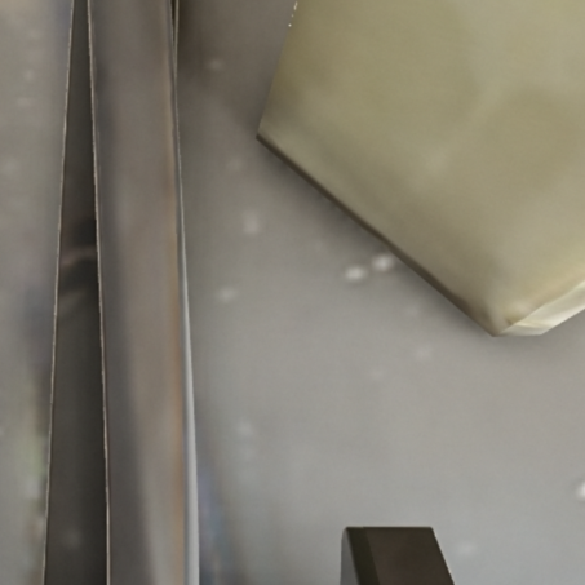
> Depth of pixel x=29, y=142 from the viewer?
217 mm
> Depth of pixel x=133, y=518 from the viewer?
164 mm
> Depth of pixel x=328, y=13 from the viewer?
153 mm
